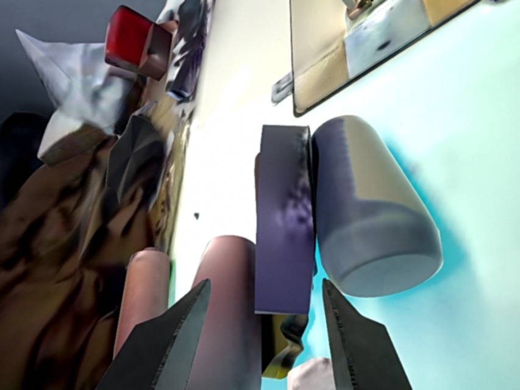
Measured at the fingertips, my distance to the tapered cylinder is two inches.
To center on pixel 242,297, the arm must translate left.
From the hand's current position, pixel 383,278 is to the right.
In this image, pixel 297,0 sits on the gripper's right.
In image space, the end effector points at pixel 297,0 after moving up.
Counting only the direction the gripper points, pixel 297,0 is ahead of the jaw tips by twelve inches.
